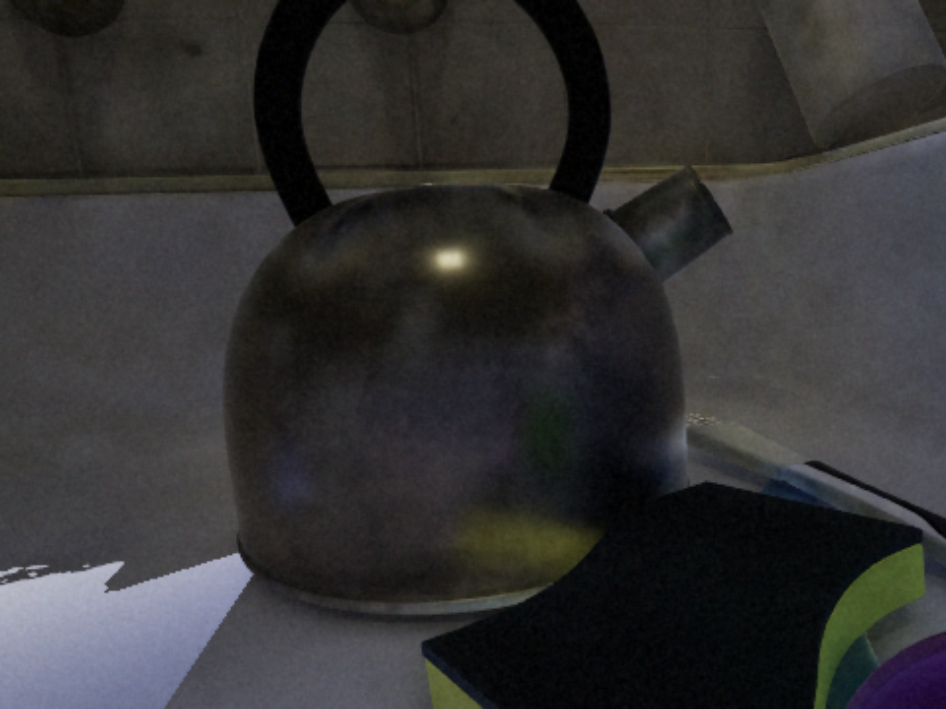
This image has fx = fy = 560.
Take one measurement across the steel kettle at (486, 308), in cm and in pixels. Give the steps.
Real size ≈ 14.5 cm
Edge pixels: (248, 283), (675, 328)
Apparent size = sqrt((675 - 248)^2 + (328 - 283)^2) = 429 px
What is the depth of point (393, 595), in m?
0.165
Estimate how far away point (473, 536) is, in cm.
16.2
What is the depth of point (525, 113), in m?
0.408
